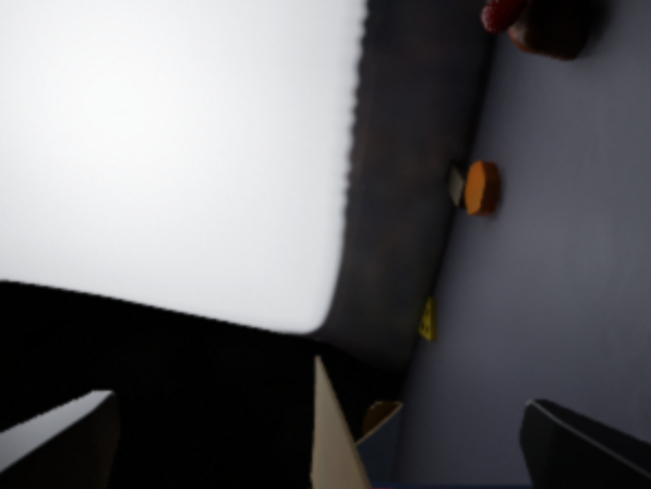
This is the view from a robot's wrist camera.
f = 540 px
[request] Is the orange block at (488,193) in front of the point at (577,225), as seen from the camera? Write 1 for yes and 0 for no.
[reply] 0
[request] Next: the point at (614,57) or the point at (545,359), which is closer to the camera?
[reply] The point at (614,57).
[request] Quick one: the brown chocolate cake at (542,20) nearer the lens than the point at (492,186)? Write 1 for yes and 0 for no.
[reply] 1
[request] Estimate depth: the point at (630,99).
[reply] Roughly 26.9 cm.
[request] Compute the depth of the point at (529,186) in camera coordinates.
[reply] Roughly 39.7 cm.
[request] What's the distance to the point at (462,400) from the camera position?
[reply] Roughly 48.0 cm.
